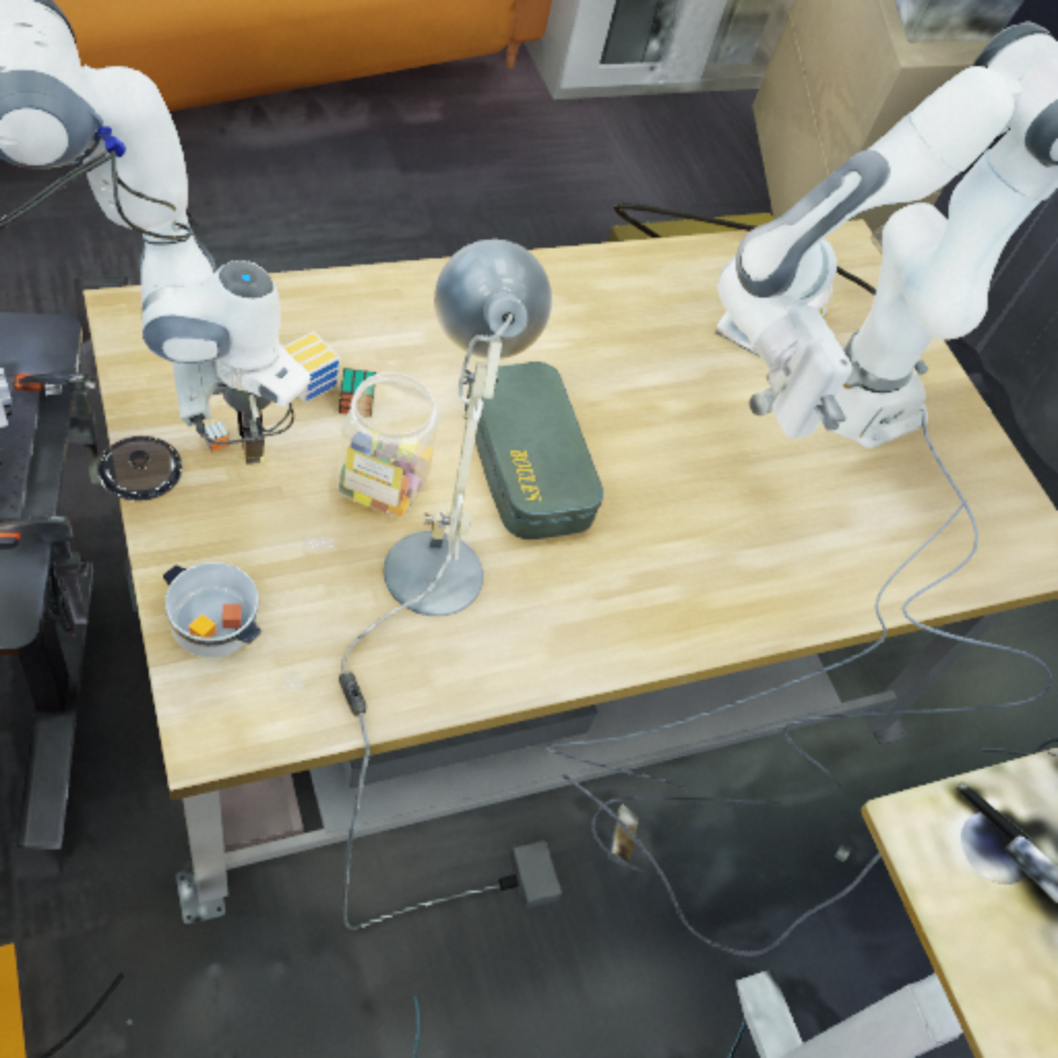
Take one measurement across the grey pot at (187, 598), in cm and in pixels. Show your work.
True size ≈ 13.6 cm
Opposite edges: (209, 562), (216, 656)
Apparent size = √((216 − 209)² + (656 − 562)²) = 94 px
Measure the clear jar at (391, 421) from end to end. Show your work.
True size ≈ 21.0 cm
Opposite edges: (375, 507), (400, 374)
Apparent size = √((400 − 375)² + (507 − 374)²) = 135 px
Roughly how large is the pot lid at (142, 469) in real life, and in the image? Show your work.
True size ≈ 12.4 cm
Opposite edges: (97, 469), (183, 469)
Apparent size = 183 − 97 = 86 px
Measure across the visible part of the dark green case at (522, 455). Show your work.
True size ≈ 17.0 cm
Opposite edges: (483, 470), (582, 433)
Apparent size = √((582 − 483)² + (470 − 433)²) = 106 px
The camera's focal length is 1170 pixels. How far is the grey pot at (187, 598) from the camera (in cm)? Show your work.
Depth = focal length × true size ÷ apparent size = 1170 × 13.6 ÷ 94 = 169.3 cm
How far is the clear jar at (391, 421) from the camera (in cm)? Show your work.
Depth = focal length × true size ÷ apparent size = 1170 × 21.0 ÷ 135 = 182.0 cm
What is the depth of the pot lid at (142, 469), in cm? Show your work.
Depth = focal length × true size ÷ apparent size = 1170 × 12.4 ÷ 86 = 168.7 cm
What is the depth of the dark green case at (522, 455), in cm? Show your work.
Depth = focal length × true size ÷ apparent size = 1170 × 17.0 ÷ 106 = 187.6 cm
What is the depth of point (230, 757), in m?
1.55
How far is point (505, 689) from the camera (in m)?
1.69
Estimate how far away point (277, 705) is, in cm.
160.8
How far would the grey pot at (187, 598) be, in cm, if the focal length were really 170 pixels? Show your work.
Depth = focal length × true size ÷ apparent size = 170 × 13.6 ÷ 94 = 24.6 cm
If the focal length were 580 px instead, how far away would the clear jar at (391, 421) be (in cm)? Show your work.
Depth = focal length × true size ÷ apparent size = 580 × 21.0 ÷ 135 = 90.2 cm
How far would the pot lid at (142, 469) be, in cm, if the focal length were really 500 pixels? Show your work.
Depth = focal length × true size ÷ apparent size = 500 × 12.4 ÷ 86 = 72.1 cm
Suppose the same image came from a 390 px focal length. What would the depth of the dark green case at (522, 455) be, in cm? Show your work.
Depth = focal length × true size ÷ apparent size = 390 × 17.0 ÷ 106 = 62.5 cm
